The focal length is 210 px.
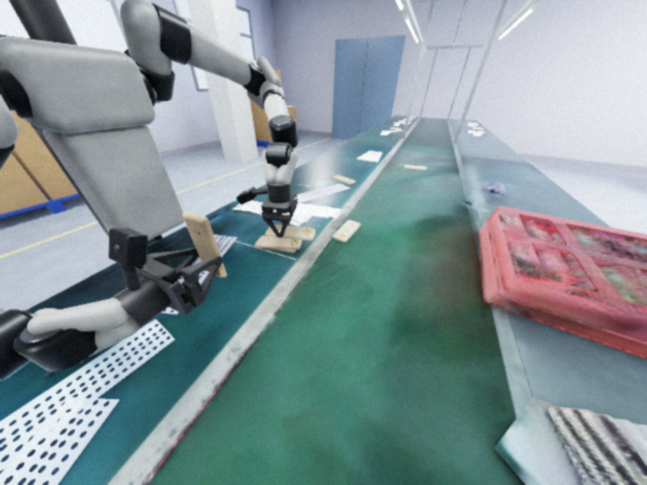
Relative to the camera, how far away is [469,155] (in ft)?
5.614

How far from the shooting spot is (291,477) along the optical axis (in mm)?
277

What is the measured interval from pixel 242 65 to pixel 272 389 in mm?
783

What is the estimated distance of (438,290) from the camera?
0.543 metres

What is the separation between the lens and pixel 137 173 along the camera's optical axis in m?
0.527

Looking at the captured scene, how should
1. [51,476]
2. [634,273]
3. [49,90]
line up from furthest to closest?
[634,273] > [49,90] > [51,476]

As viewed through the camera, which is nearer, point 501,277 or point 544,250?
point 501,277

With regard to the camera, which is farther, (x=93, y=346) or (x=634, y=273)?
(x=634, y=273)

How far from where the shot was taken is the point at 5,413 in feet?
1.050

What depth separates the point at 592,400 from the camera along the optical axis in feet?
1.149

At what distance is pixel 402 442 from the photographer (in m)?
0.307

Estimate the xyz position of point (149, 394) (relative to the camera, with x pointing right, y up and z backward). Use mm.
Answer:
(-281, -245, -344)

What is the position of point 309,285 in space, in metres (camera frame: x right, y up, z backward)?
(-0.035, -0.110, -0.547)

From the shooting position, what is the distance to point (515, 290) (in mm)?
446

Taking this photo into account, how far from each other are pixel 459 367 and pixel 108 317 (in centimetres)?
55.0

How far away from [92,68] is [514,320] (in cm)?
98.7

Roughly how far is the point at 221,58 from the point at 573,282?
0.952 m

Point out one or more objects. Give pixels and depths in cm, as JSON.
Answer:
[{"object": "pale conveyor belt rail", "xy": [265, 311], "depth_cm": 47.5}, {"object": "red tray", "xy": [576, 306], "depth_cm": 40.7}, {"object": "white dot sheet", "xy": [141, 342], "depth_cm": 41.1}]
